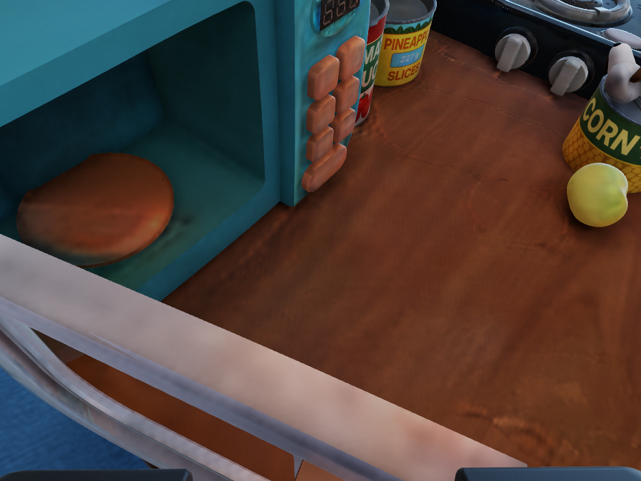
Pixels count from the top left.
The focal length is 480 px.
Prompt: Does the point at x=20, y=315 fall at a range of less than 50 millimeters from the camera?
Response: No.

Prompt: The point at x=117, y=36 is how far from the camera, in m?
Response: Looks like 0.15 meters.

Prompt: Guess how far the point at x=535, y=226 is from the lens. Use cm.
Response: About 32 centimeters.

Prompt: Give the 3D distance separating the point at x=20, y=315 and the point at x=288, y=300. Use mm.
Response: Just about 178 millimeters.

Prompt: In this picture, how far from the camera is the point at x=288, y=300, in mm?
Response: Looks like 272 millimeters.

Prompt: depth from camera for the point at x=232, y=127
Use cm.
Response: About 27 centimeters.

